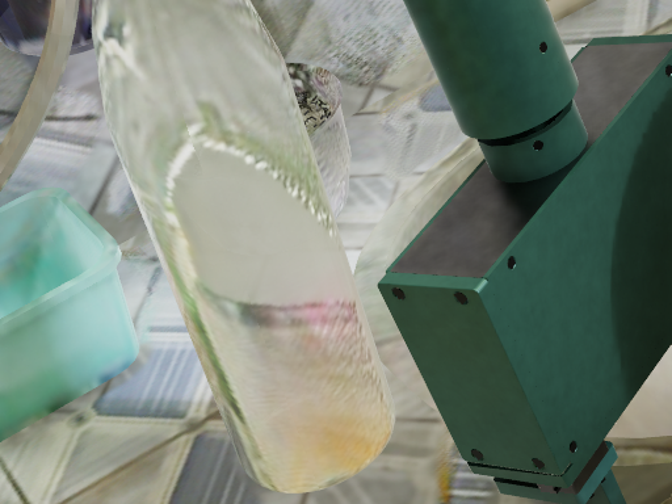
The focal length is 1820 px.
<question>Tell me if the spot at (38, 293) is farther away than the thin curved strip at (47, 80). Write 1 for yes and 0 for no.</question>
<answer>1</answer>
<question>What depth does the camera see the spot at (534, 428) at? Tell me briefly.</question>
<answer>From where the picture was taken, the spot at (534, 428) is about 608 mm away.</answer>
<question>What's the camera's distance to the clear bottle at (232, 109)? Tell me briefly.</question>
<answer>The clear bottle at (232, 109) is at a depth of 697 mm.</answer>
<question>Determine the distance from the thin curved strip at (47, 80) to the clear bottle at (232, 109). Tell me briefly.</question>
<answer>From the thin curved strip at (47, 80) to the clear bottle at (232, 109) it is 174 mm.</answer>
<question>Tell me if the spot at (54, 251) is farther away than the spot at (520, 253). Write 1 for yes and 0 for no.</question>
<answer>1</answer>
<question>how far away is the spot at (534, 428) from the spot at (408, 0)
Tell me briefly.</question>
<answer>The 3D distance between the spot at (408, 0) and the spot at (534, 428) comes to 148 mm.</answer>
